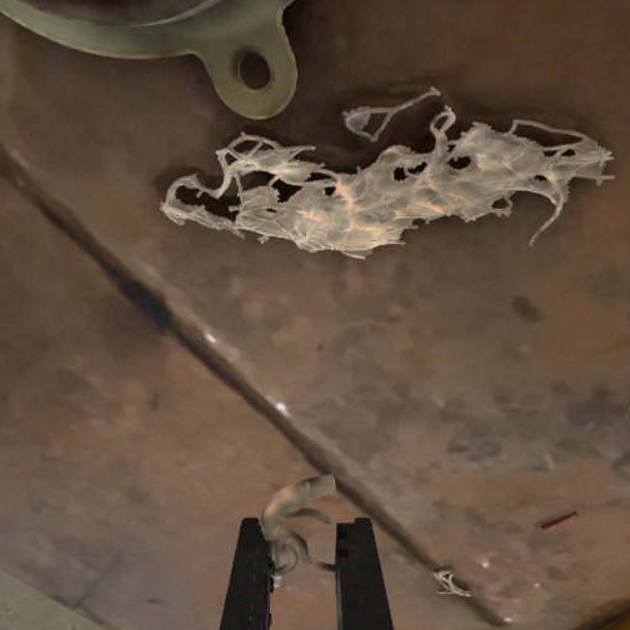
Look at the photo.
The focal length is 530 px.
Distance of the spot at (423, 18) from the lens? Tell me briefly.
Answer: I'd estimate 133 mm.
camera to the spot at (74, 491) distance pls
Tell me briefly.
Answer: Close to 212 mm.
I need to know: is the spot at (50, 488) nearer the camera than the spot at (490, 65) is?
Answer: nope
What depth does the camera see the spot at (576, 368) at? Tell me briefly.
Answer: 188 mm or so.
